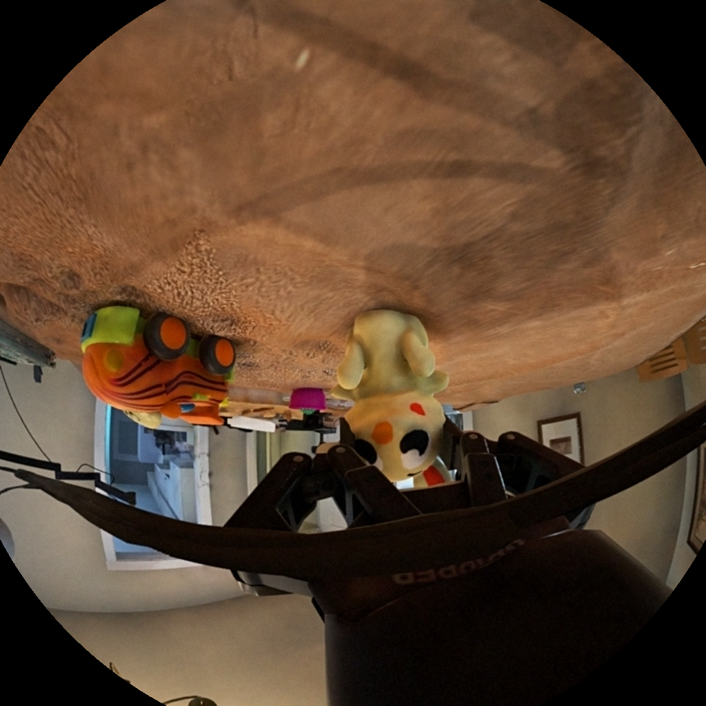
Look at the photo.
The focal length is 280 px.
**Question:** Depth estimate for the yellow toy at (391, 357), please.
1. 147 mm 2. 104 mm
**Answer:** 1

**Question:** Determine whether point (433, 464) is located at a distance greater than 350 mm from the camera.
1. No 2. Yes
**Answer:** 1

**Question:** Work out how far the pink container at (307, 400) is from the camera's viewpoint.
1. 847 mm 2. 388 mm
**Answer:** 2

**Question:** point (478, 501) further from lens than the orange toy at (151, 374)
1. Yes 2. No
**Answer:** 2

